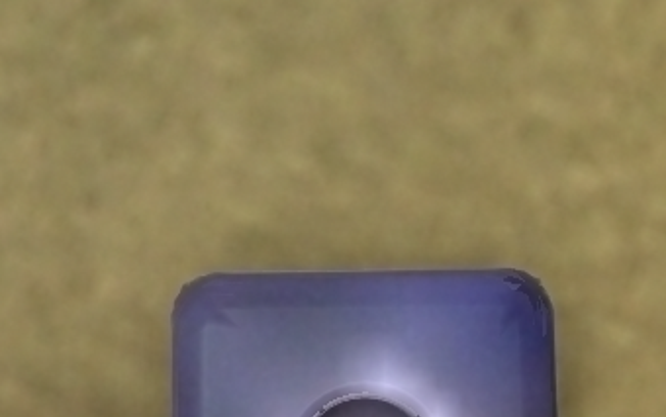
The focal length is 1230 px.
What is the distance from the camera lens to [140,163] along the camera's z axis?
14.5 cm

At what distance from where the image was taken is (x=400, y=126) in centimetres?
14.5

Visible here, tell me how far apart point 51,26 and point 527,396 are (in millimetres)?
75

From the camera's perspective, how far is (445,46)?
0.482ft

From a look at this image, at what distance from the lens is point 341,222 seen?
0.14m

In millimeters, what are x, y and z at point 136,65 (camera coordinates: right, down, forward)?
(-23, -17, 147)

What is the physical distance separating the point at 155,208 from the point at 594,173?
0.168ft

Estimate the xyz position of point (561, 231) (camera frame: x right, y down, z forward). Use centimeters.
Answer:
(2.7, 0.3, 14.3)

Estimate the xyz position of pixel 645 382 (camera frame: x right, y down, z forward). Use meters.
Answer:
(0.036, 0.020, 0.140)

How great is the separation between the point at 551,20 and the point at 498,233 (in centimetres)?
2.7

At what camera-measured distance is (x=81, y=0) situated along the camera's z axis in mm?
148

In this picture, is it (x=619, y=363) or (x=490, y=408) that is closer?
(x=490, y=408)

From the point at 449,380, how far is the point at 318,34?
0.06 metres

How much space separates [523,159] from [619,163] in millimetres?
11

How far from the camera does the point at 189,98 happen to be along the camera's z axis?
0.479 feet

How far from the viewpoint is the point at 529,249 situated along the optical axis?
5.61 inches

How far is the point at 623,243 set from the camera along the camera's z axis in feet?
0.47

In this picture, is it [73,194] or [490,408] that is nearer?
[490,408]

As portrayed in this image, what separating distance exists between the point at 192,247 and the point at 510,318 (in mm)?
48

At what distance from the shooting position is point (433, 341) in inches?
4.19
